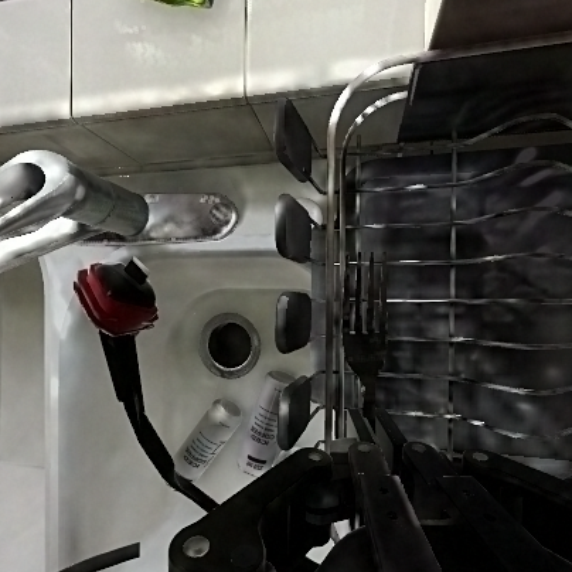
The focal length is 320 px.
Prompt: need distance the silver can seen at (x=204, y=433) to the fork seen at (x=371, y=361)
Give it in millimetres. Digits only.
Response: 425

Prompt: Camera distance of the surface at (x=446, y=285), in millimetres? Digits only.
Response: 280

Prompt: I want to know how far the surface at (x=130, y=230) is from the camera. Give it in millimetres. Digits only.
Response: 339

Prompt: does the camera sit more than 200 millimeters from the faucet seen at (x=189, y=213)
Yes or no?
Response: Yes

